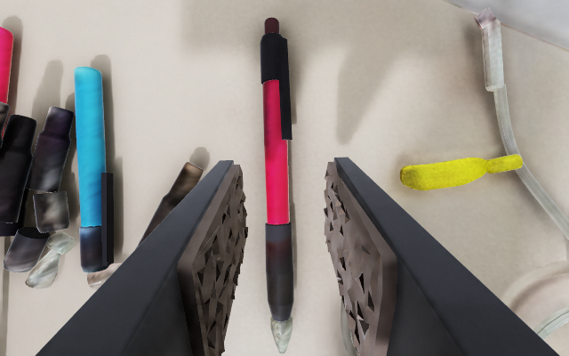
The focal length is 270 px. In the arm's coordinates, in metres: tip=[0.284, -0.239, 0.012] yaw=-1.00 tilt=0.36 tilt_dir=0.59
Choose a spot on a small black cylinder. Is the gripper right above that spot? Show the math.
Small black cylinder: pixel (47, 156)
Spot straight below the gripper: (285, 195)
Error right in the image ≈ -0.097 m
Error up in the image ≈ 0.019 m
Image right, in the arm's axes = (cos(yaw), sin(yaw)) = (cos(-1.00), sin(-1.00)) = (0.540, -0.841)
Image up, in the arm's axes = (-sin(yaw), cos(yaw)) = (0.841, 0.540)
Move = error right * image right + error up * image up = -0.097 * (0.540, -0.841) + 0.019 * (0.841, 0.540) = (-0.036, 0.092) m
Target = tip + move = (0.284, -0.239) + (-0.036, 0.092) = (0.248, -0.147) m
Distance to move = sqrt((-0.036)^2 + 0.092^2) = 0.099 m
Lined up (within 0.02 m)? 0.099 >= 0.02, so no
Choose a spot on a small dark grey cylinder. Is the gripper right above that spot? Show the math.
Small dark grey cylinder: pixel (52, 205)
Spot straight below the gripper: (285, 195)
Error right in the image ≈ -0.097 m
Error up in the image ≈ -0.001 m
Image right, in the arm's axes = (cos(yaw), sin(yaw)) = (cos(-1.00), sin(-1.00)) = (0.540, -0.841)
Image up, in the arm's axes = (-sin(yaw), cos(yaw)) = (0.841, 0.540)
Move = error right * image right + error up * image up = -0.097 * (0.540, -0.841) + (-0.001) * (0.841, 0.540) = (-0.053, 0.081) m
Target = tip + move = (0.284, -0.239) + (-0.053, 0.081) = (0.231, -0.158) m
Distance to move = sqrt((-0.053)^2 + 0.081^2) = 0.097 m
Lined up (within 0.02 m)? 0.097 >= 0.02, so no
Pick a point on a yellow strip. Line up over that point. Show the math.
Yellow strip: pixel (460, 173)
Spot straight below the gripper: (285, 195)
Error right in the image ≈ 0.078 m
Error up in the image ≈ 0.006 m
Image right, in the arm's axes = (cos(yaw), sin(yaw)) = (cos(-1.00), sin(-1.00)) = (0.540, -0.841)
Image up, in the arm's axes = (-sin(yaw), cos(yaw)) = (0.841, 0.540)
Move = error right * image right + error up * image up = 0.078 * (0.540, -0.841) + 0.006 * (0.841, 0.540) = (0.047, -0.062) m
Target = tip + move = (0.284, -0.239) + (0.047, -0.062) = (0.331, -0.301) m
Distance to move = sqrt(0.047^2 + (-0.062)^2) = 0.078 m
Lined up already (within 0.02 m)? 0.078 >= 0.02, so no
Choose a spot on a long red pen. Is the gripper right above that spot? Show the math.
Long red pen: pixel (268, 52)
Spot straight below the gripper: (285, 195)
Error right in the image ≈ -0.005 m
Error up in the image ≈ 0.058 m
Image right, in the arm's axes = (cos(yaw), sin(yaw)) = (cos(-1.00), sin(-1.00)) = (0.540, -0.841)
Image up, in the arm's axes = (-sin(yaw), cos(yaw)) = (0.841, 0.540)
Move = error right * image right + error up * image up = -0.005 * (0.540, -0.841) + 0.058 * (0.841, 0.540) = (0.046, 0.036) m
Target = tip + move = (0.284, -0.239) + (0.046, 0.036) = (0.330, -0.203) m
Distance to move = sqrt(0.046^2 + 0.036^2) = 0.058 m
Lined up (within 0.02 m)? 0.058 >= 0.02, so no
